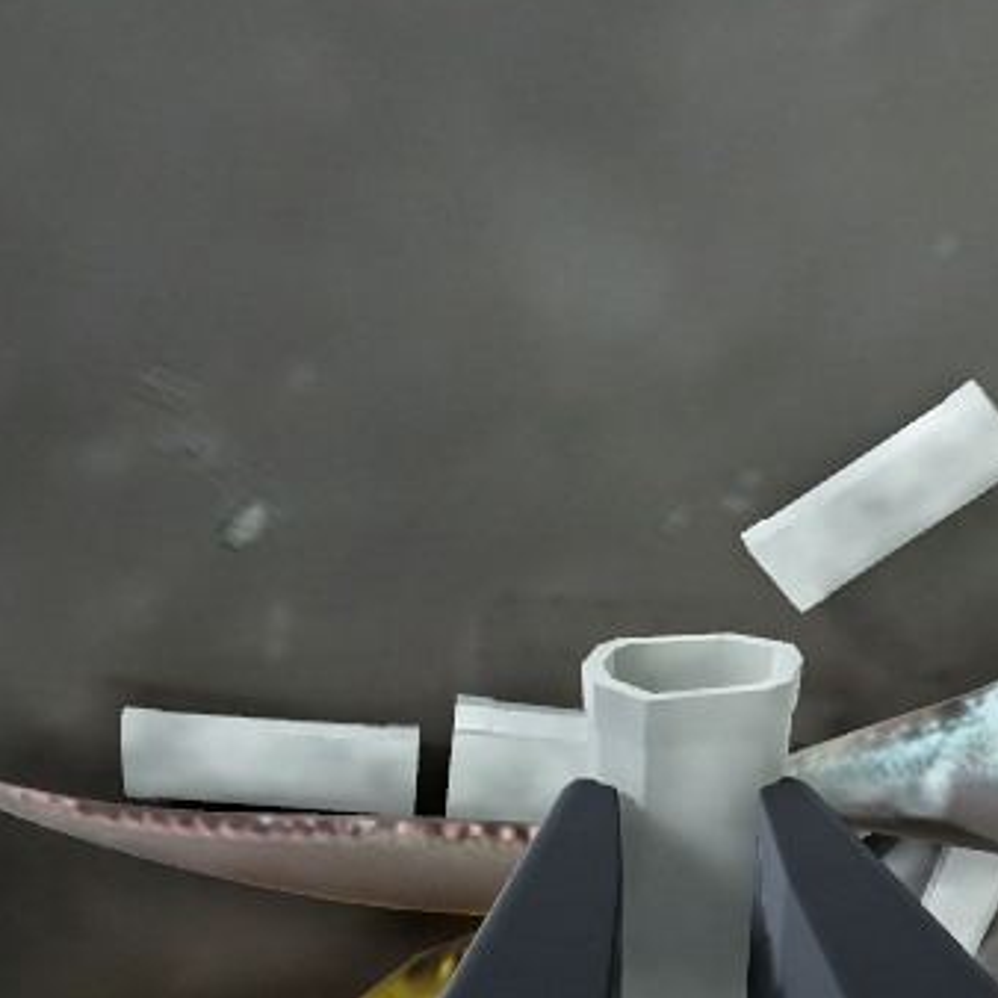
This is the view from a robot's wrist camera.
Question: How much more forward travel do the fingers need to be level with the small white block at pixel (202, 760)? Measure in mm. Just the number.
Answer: 64

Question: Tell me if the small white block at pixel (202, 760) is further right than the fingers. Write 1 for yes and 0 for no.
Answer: 0

